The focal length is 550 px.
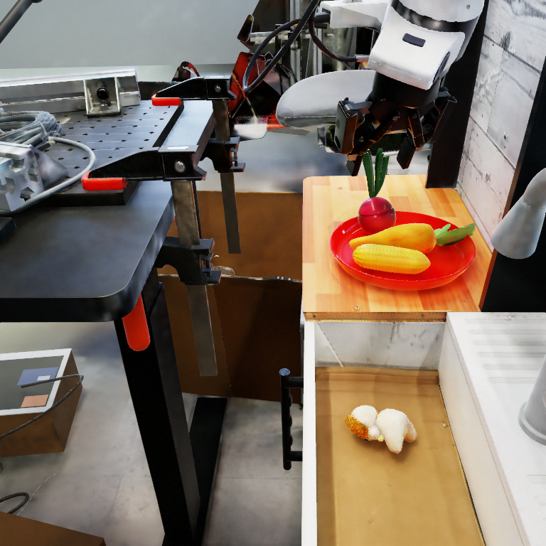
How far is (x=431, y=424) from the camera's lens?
1.965ft

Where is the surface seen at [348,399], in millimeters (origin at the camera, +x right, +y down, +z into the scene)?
(87, 145, 625)

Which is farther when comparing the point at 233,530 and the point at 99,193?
the point at 233,530

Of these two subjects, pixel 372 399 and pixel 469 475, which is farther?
pixel 372 399

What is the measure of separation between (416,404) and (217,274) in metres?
0.277

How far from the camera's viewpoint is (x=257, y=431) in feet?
3.960

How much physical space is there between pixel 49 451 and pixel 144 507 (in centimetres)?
27.0

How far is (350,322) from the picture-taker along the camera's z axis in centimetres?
62.4

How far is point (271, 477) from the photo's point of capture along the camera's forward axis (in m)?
1.104

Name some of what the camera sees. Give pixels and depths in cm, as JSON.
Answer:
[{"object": "yellow corn", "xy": [383, 257], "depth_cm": 65.5}, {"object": "small white toy", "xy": [394, 431], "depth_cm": 54.3}, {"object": "red radish", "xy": [379, 210], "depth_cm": 72.1}, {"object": "grey faucet spout", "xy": [520, 242], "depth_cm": 45.6}]

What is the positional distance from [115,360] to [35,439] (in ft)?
1.041

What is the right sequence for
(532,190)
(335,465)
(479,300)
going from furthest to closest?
(479,300), (335,465), (532,190)

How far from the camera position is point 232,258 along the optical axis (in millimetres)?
1513

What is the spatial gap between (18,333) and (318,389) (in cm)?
119.2

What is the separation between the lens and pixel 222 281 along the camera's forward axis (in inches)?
41.22

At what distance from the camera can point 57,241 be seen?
42.9 centimetres

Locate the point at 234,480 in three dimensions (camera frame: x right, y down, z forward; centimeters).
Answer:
(-7.7, 41.9, 110.0)

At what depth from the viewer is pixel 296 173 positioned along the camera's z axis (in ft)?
8.278
